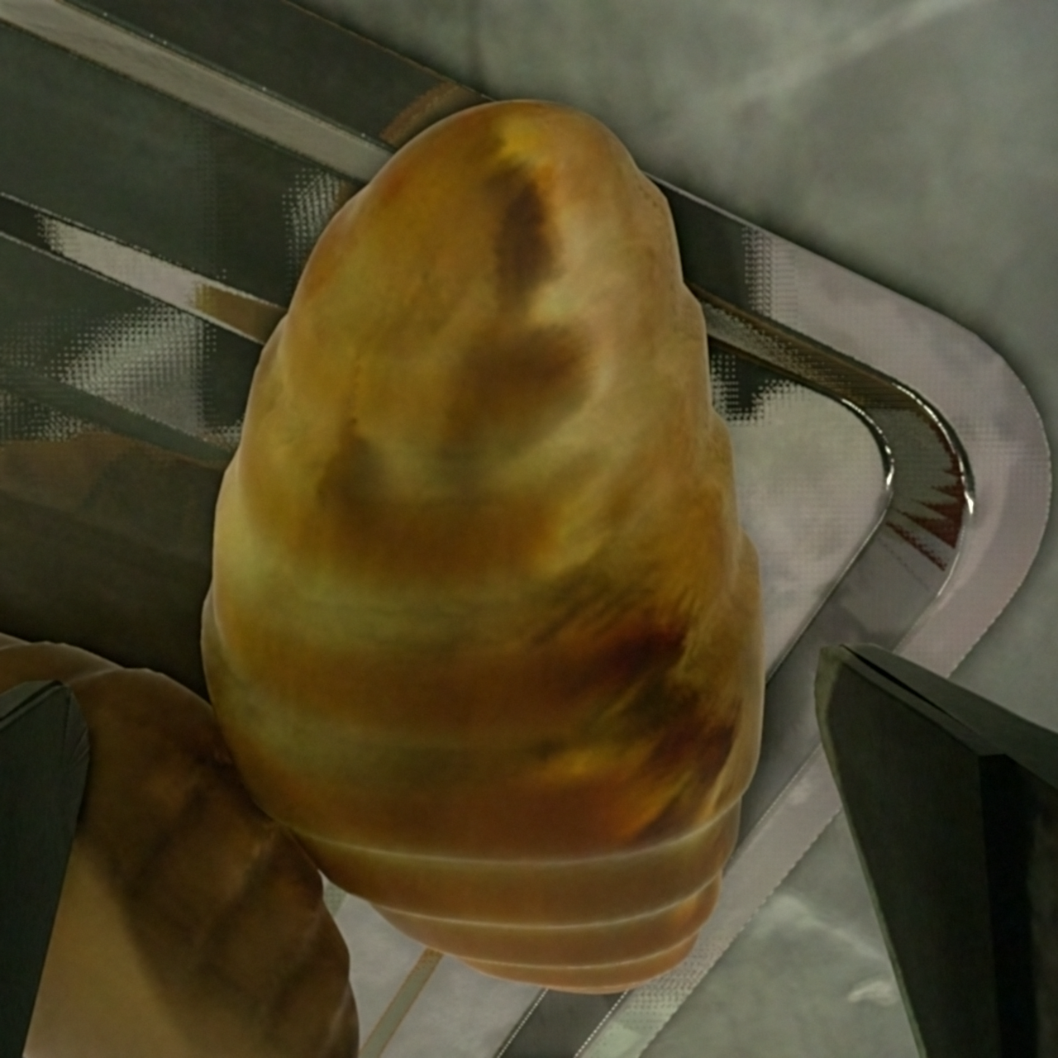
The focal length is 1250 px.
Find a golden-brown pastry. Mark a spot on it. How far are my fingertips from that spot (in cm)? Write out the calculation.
Where the fingertips would meet: at (457, 648), depth ≈ 14.6 cm
Golden-brown pastry: at (417, 668), depth ≈ 14.4 cm
Ahead = object depth - fingertip depth = 14.4 - 14.6 = -0.2 cm
Right of the fingertips ≈ -0.4 cm
Down from the fingertips ≈ 0.2 cm
Straight-line distance = √(ahead² + right² + down²) = √((-0.2)² + (-0.4)² + 0.2²) = 0.5 cm
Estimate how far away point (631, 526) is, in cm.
14.1
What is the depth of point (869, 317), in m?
0.160
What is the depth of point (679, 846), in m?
0.166
